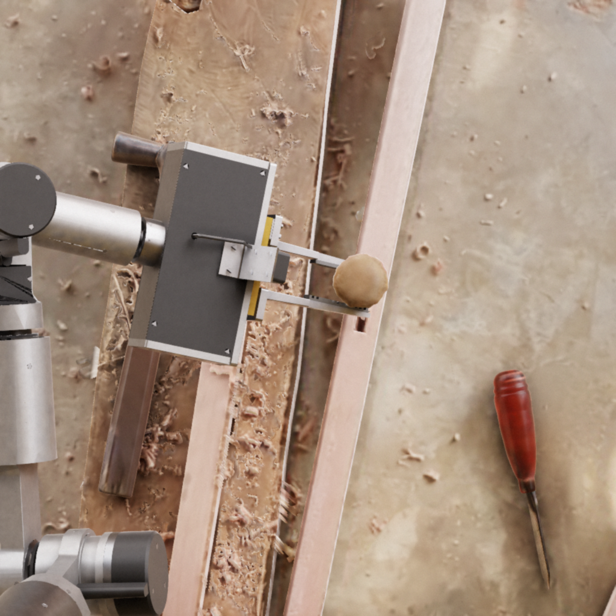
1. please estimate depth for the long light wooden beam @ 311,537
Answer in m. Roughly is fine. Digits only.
1.9
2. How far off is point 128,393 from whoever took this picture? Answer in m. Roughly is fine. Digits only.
1.8
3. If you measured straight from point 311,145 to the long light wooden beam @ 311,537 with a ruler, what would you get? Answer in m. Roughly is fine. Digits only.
0.3
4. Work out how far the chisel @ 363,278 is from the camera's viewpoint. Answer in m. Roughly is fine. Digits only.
1.7
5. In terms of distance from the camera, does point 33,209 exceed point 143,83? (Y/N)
N
